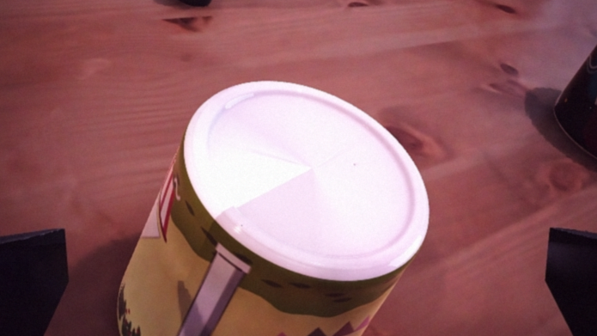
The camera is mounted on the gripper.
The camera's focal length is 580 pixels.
which is deeper point [283, 111] or point [536, 264]
Reply in plain English.
Answer: Point [536, 264] is farther.
whats closer to the camera the yellow-green coffee cup near [274, 207] or point [126, 126]
Reply in plain English.
Answer: The yellow-green coffee cup near [274, 207] sits closer.
How far apart, point to point, are point [436, 132] and the yellow-green coffee cup near [274, 207]? Reply in plain English.
Answer: ~211 mm
